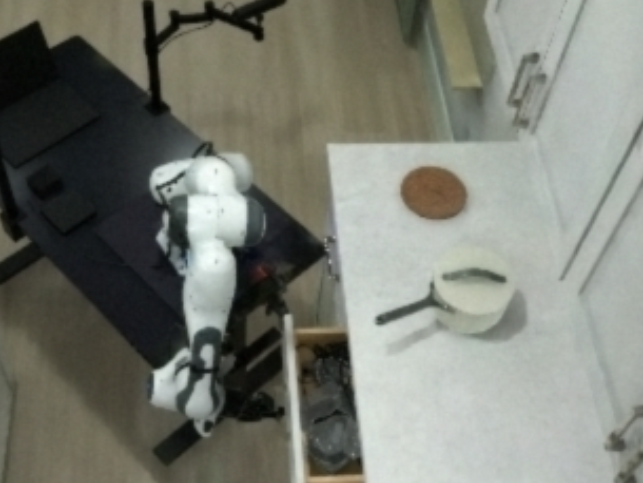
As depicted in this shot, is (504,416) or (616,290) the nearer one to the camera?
(616,290)

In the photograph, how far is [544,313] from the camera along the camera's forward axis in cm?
238.4

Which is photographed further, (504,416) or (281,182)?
(281,182)

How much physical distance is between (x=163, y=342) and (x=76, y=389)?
2.930 feet

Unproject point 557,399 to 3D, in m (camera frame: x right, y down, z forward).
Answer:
(0.566, 0.380, 2.243)

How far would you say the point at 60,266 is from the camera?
8.364 feet

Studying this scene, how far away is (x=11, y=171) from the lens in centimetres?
273.2

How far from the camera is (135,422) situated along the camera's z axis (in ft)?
10.26

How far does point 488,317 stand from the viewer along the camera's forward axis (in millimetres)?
2251

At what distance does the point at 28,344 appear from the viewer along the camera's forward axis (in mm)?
3262

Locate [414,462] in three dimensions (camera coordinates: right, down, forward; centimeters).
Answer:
(20.9, 50.3, 211.8)

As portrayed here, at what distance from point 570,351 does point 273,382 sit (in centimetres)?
124.2

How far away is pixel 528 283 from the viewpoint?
7.982 ft

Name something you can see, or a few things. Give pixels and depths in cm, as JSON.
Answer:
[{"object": "drawer", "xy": [306, 473], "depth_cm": 219.3}, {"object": "laptop", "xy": [32, 125], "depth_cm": 282.5}, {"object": "white lid", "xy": [469, 277], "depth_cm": 228.6}]

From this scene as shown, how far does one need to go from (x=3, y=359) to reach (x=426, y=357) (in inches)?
54.58

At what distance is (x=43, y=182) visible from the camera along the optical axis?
8.722ft

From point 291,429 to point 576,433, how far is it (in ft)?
2.20

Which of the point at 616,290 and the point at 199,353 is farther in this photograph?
the point at 199,353
